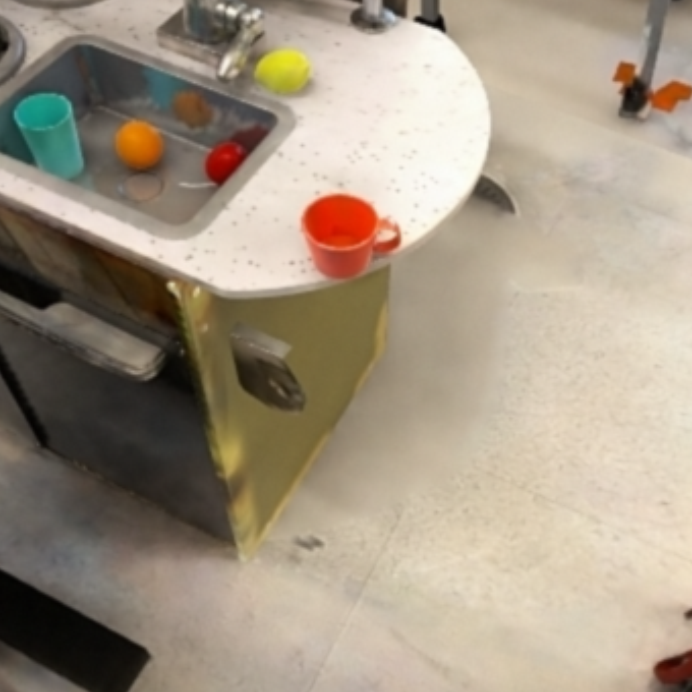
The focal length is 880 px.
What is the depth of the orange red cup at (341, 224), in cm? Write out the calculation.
Real size ≈ 6.1 cm
Edge pixels: (322, 197), (368, 262)
Apparent size = √((368 - 322)² + (262 - 197)²) = 80 px
Distance from the camera = focal length × real size / apparent size = 880 × 6.1 / 80 = 67.1 cm
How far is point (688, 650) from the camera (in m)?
1.089
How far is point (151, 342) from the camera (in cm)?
79.1
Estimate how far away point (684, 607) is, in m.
1.121
